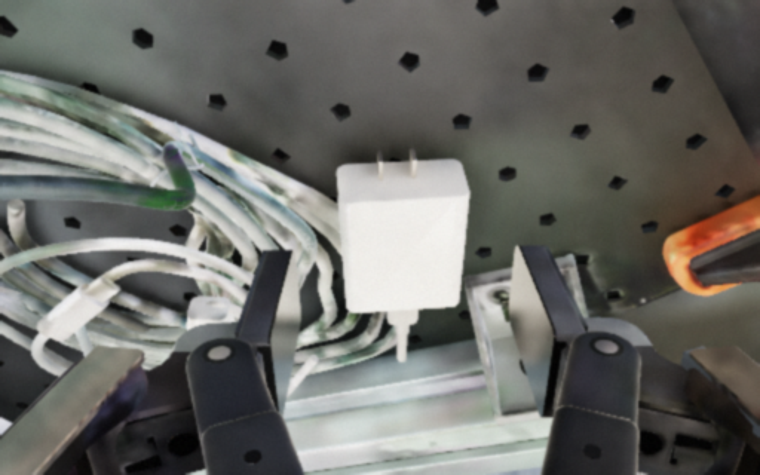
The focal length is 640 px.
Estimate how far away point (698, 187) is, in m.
0.205
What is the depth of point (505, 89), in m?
0.181
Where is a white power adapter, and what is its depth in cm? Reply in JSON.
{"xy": [428, 202], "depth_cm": 18.3}
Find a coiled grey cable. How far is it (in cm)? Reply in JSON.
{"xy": [71, 135], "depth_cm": 16.8}
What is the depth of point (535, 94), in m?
0.182
